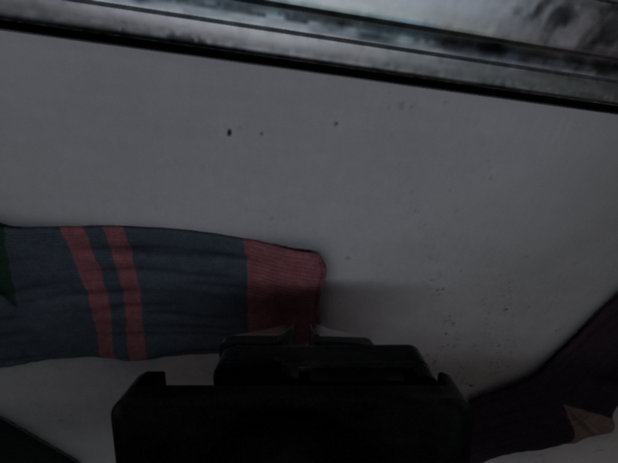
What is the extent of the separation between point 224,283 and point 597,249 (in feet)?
0.79

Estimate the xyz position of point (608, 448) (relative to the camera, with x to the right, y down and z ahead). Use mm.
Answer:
(309, 224, 365)

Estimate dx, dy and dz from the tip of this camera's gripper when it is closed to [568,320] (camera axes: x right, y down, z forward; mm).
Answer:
(196, 5, 59)

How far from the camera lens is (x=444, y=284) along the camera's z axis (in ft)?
0.76

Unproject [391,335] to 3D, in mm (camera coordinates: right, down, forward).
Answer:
(58, 74, 250)

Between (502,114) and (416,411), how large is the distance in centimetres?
15.2

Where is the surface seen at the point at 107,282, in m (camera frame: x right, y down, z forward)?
(-0.115, 0.029, 0.201)

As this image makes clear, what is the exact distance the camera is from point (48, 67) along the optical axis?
0.15 metres

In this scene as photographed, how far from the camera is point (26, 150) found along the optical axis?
16.4 centimetres

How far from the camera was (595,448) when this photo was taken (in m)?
0.36

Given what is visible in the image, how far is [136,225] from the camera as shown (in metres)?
0.19

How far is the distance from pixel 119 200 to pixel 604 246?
293mm

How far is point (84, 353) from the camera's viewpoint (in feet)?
0.74

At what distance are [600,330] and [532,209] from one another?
0.13 metres

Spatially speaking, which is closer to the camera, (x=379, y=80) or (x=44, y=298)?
(x=379, y=80)

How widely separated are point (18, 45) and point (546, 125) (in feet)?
0.81

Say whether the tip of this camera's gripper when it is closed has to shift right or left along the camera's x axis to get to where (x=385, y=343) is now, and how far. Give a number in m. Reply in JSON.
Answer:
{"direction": "right", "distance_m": 0.059}

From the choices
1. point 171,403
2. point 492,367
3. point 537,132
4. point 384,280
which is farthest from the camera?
point 492,367

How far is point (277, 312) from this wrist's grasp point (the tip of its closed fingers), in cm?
2.5

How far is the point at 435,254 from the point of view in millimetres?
218

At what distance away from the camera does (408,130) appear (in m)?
0.18

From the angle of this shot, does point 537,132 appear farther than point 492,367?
No

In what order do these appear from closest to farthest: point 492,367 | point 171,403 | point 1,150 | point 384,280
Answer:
1. point 171,403
2. point 1,150
3. point 384,280
4. point 492,367

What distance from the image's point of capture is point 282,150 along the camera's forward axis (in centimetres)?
17.7

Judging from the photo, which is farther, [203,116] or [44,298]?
[44,298]

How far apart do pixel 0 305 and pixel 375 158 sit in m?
0.23

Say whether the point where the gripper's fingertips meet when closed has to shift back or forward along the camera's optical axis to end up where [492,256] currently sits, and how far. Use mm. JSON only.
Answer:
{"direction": "forward", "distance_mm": 22}
